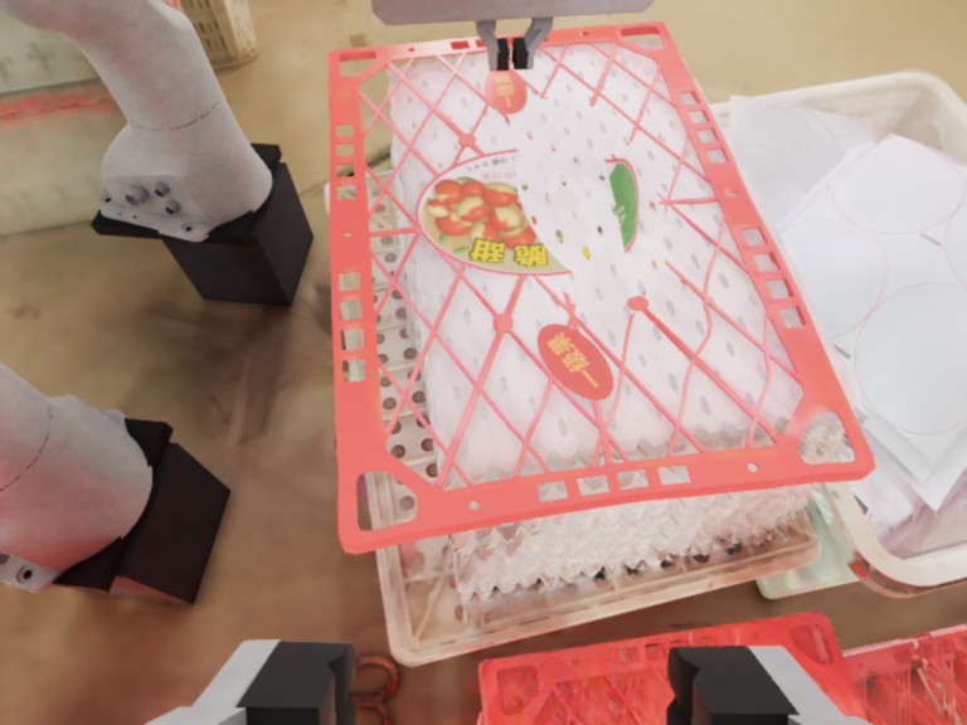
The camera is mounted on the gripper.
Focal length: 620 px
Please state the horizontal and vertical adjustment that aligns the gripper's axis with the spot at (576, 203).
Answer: right: 5.3 cm; up: 13.0 cm
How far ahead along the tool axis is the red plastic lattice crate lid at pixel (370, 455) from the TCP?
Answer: around 25.1 cm
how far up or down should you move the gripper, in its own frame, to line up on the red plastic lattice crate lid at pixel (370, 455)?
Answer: down: 2.5 cm
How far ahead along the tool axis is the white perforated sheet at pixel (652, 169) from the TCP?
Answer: around 38.1 cm
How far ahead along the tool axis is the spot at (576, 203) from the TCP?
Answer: around 35.7 cm
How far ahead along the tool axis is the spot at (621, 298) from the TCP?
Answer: around 31.4 cm
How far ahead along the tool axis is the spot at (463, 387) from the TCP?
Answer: around 28.6 cm
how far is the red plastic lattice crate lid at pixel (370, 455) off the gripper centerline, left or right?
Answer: left: 7.1 cm
